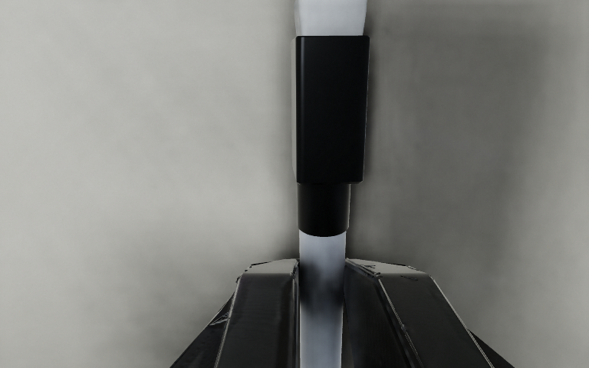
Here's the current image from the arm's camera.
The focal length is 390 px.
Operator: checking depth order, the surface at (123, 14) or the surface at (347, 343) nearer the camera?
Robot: the surface at (123, 14)
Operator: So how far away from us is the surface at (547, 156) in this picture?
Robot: 81 mm
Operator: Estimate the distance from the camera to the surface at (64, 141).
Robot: 73 mm
